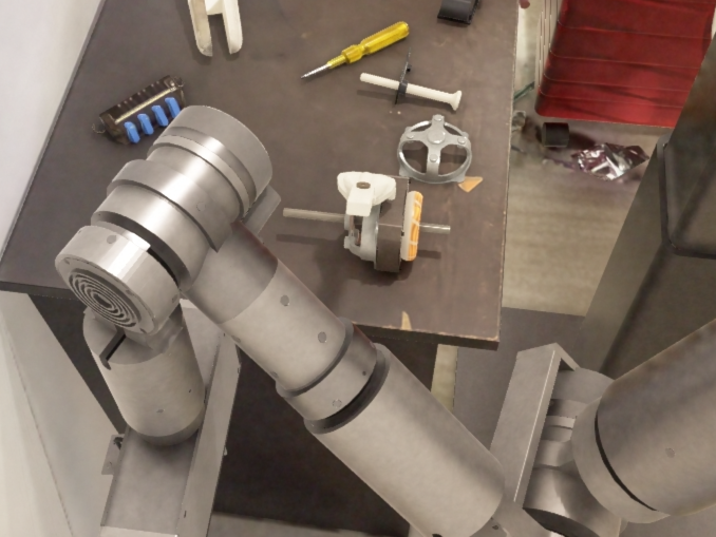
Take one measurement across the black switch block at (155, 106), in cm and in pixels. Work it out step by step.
Actual size: about 8.6 cm
Endpoints: (110, 133), (182, 91)
Apparent size = sqrt((182 - 110)^2 + (133 - 91)^2) = 83 px
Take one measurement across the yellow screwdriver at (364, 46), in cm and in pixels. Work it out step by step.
Actual size: about 13.3 cm
Endpoints: (301, 78), (408, 26)
Apparent size = sqrt((408 - 301)^2 + (78 - 26)^2) = 119 px
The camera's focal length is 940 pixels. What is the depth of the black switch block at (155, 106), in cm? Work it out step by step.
Depth = focal length * actual size / apparent size = 940 * 8.6 / 83 = 97.4 cm
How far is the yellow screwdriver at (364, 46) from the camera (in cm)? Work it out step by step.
Depth = focal length * actual size / apparent size = 940 * 13.3 / 119 = 105.1 cm
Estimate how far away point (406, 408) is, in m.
0.478
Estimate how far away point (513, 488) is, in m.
0.545
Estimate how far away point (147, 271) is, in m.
0.405
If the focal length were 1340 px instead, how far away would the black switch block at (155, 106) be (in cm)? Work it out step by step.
Depth = focal length * actual size / apparent size = 1340 * 8.6 / 83 = 138.8 cm
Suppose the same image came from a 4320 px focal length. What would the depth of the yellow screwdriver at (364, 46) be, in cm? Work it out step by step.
Depth = focal length * actual size / apparent size = 4320 * 13.3 / 119 = 482.8 cm
